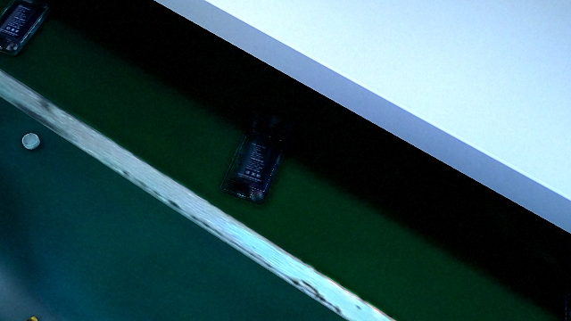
closest between the point at [171, 4] and the point at [459, 111]	the point at [459, 111]
range to the point at [348, 267]	90cm
the point at [229, 72] z-depth	106cm
true distance the point at [459, 111] to the point at [308, 108]	54cm
estimated 3D distance, the point at [348, 267] to the point at [328, 250]	4cm
the point at [328, 250] depth value	91cm
the point at [308, 108] z-depth	103cm
